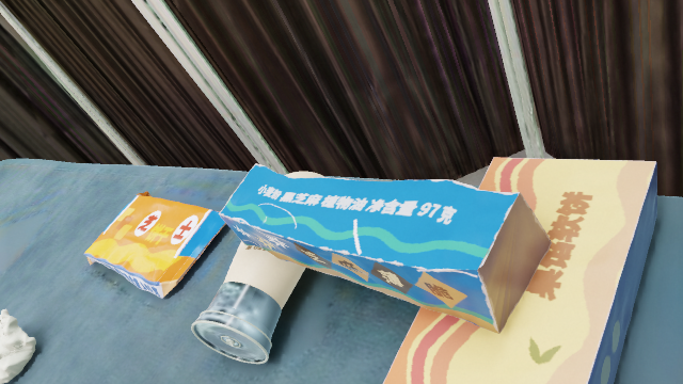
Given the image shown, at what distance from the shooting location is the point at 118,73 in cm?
94.9

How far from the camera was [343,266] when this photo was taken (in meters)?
0.281

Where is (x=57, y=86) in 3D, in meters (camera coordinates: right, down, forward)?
(-0.651, -0.241, 1.099)

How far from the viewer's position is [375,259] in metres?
0.243

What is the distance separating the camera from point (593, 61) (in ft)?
2.340

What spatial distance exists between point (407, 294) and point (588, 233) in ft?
0.334

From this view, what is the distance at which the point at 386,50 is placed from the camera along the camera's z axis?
0.855 meters

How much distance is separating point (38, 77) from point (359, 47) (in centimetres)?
74.8

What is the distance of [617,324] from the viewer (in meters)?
0.236

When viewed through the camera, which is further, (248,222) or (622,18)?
(622,18)

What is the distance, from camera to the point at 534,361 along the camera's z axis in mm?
221

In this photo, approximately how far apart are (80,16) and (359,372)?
32.98 inches

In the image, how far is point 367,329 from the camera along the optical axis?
33.0cm

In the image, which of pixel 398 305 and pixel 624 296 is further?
pixel 398 305

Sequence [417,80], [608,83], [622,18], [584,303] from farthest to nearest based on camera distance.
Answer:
[417,80] → [608,83] → [622,18] → [584,303]

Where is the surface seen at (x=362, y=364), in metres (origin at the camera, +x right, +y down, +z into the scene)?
(0.014, 0.112, 0.313)

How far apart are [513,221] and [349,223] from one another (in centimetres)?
8.9
